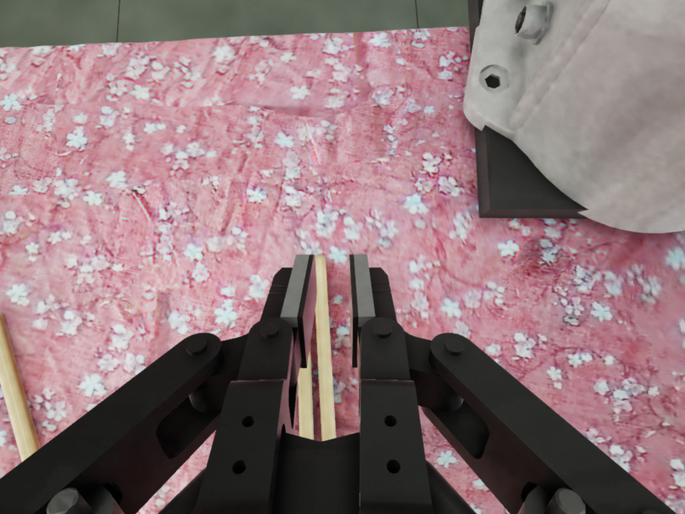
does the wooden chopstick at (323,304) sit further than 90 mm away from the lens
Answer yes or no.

Yes.

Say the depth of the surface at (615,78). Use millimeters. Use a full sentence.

The distance from the camera to the surface at (615,78) is 139 mm.

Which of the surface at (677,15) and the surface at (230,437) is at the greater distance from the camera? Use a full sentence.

Comparing the surface at (677,15) with the surface at (230,437), the object at greater depth is the surface at (677,15).

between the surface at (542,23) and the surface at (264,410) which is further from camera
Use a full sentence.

Of the pair the surface at (542,23) and the surface at (264,410), the one farther out is the surface at (542,23).

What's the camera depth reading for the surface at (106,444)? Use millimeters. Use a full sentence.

The distance between the lens and the surface at (106,444) is 77 mm.

